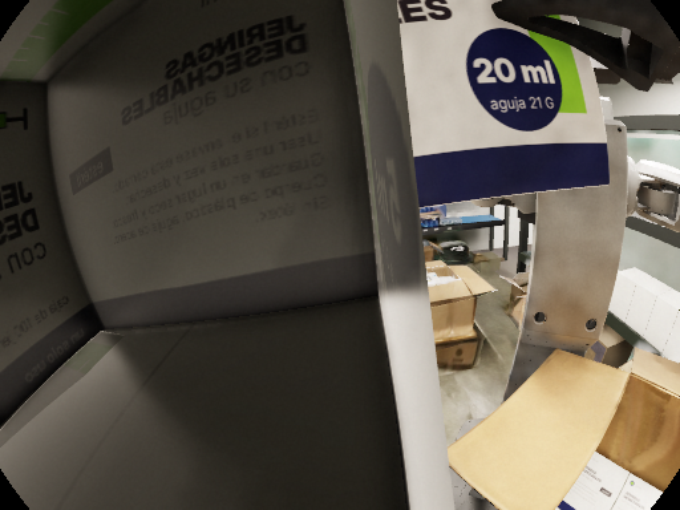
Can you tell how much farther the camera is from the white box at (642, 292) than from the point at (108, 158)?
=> Around 81.5 centimetres deeper.
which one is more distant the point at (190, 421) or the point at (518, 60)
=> The point at (518, 60) is farther.
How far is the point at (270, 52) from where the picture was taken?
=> 6.9 centimetres.
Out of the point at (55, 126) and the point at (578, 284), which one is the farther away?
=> The point at (578, 284), I'd say.
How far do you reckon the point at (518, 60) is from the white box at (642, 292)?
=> It comes to 188.8 centimetres.
